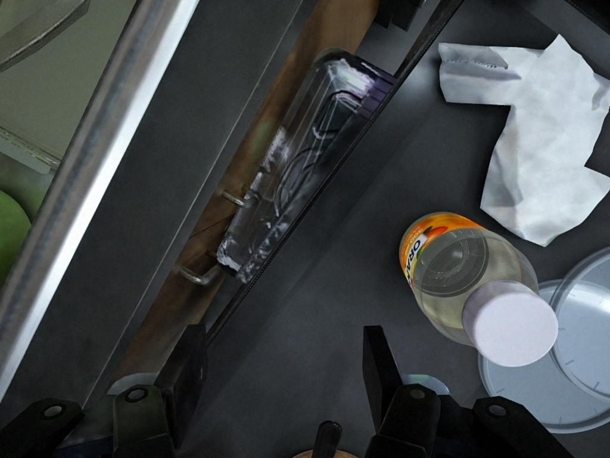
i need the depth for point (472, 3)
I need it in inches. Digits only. 11.2
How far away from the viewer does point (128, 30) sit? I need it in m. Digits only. 0.272
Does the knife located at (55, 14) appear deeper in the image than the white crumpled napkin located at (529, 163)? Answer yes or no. yes
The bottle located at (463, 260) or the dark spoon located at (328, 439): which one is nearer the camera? bottle
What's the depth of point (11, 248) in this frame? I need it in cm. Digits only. 39.4
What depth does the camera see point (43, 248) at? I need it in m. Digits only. 0.300
